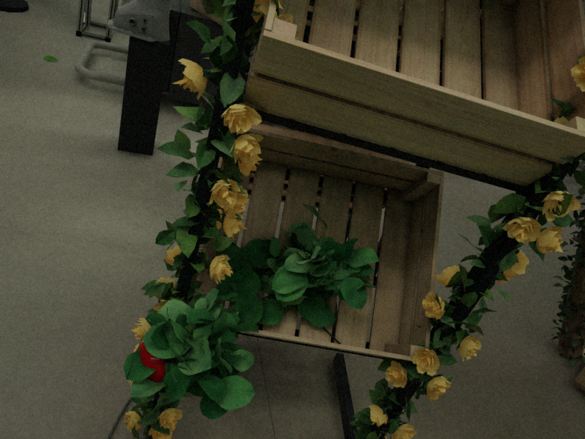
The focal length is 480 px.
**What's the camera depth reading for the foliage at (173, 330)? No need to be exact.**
0.7 m

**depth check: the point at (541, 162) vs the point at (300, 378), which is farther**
the point at (300, 378)

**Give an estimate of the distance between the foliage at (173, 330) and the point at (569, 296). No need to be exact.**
1.4 m

